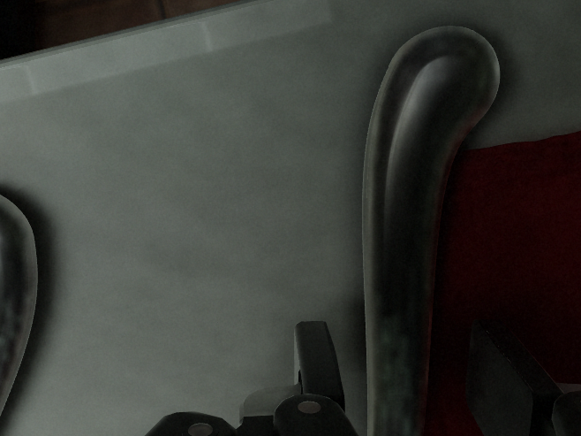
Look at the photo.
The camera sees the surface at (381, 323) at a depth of 0.173 m.
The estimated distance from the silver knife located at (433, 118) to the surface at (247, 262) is 0.059 m.
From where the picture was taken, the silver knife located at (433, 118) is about 0.158 m away.
